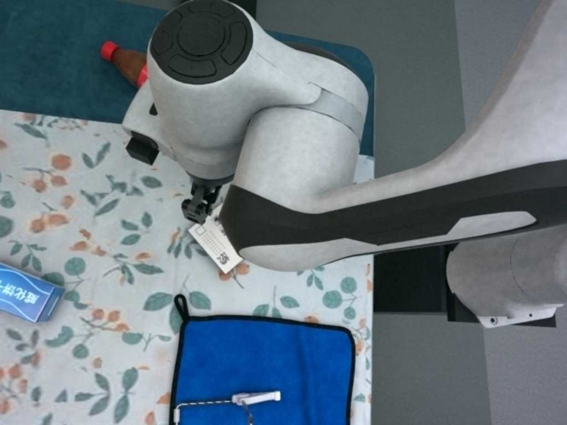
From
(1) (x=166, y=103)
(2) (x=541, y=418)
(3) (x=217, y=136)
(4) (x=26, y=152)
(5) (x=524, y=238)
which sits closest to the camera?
(1) (x=166, y=103)

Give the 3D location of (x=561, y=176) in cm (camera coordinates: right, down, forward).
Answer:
(12.3, -1.6, 18.4)

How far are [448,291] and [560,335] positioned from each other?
118.1cm

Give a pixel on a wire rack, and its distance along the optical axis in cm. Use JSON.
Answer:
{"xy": [239, 399], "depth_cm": 61.1}

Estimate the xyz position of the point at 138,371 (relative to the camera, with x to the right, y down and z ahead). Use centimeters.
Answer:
(-21.7, 23.7, 62.4)

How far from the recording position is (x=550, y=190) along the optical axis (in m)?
0.188

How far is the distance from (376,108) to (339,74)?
4.622 feet

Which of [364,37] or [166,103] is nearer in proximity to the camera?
[166,103]

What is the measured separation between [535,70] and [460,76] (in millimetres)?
1790

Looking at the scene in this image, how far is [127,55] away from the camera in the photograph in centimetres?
68.2

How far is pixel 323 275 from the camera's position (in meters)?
0.715

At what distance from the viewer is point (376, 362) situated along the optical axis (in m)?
1.427

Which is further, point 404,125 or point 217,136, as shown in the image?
point 404,125

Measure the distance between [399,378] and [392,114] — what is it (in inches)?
38.95

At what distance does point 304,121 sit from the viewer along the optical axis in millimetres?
306

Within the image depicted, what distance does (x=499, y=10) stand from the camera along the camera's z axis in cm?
190.7

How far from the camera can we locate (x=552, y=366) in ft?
5.110

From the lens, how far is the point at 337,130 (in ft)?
1.024
